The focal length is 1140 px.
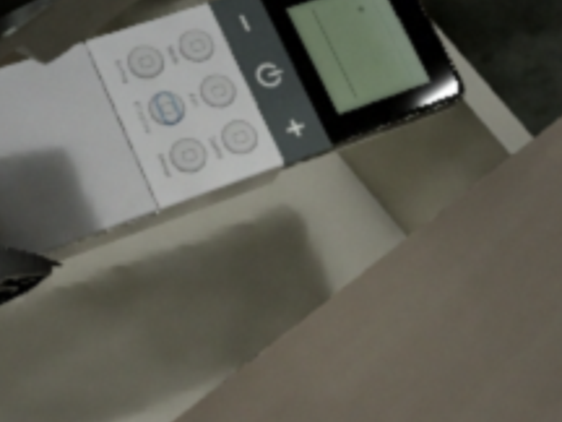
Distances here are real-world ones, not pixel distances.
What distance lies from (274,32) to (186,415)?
0.114 metres

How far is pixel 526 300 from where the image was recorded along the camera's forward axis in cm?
35.3

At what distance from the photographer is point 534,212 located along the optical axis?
364 mm

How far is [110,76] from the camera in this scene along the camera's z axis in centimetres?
32.0

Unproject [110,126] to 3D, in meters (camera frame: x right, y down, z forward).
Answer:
(-0.047, -0.023, 0.315)

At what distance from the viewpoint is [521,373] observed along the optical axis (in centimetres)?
34.4

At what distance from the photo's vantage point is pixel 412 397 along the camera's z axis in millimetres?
333

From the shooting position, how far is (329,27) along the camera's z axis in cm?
34.1

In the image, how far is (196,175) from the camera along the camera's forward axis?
31.6 centimetres

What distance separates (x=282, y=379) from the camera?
0.325 metres

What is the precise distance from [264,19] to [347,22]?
26 millimetres

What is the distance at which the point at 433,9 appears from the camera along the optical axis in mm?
788

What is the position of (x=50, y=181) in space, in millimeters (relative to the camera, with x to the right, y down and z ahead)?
(-62, -8, 306)

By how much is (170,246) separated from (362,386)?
17.8 cm

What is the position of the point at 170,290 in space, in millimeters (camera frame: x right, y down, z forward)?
(-47, 34, 482)

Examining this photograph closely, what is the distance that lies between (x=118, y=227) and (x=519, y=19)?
0.551 metres

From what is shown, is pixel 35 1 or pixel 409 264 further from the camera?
pixel 409 264

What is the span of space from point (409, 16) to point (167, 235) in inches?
7.09
